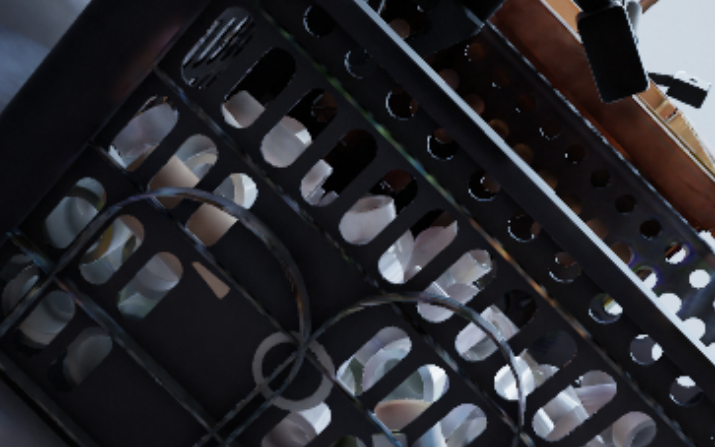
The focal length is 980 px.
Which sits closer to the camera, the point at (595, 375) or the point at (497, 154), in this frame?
the point at (497, 154)
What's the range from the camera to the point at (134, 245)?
approx. 42.0 centimeters
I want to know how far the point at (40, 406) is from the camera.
approx. 39.7 centimeters
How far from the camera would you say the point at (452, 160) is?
approx. 34.2 centimeters
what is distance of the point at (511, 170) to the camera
approx. 32.4 centimeters
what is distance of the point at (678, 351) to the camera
approx. 32.6 centimeters
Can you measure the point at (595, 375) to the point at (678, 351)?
approx. 24.8 centimeters
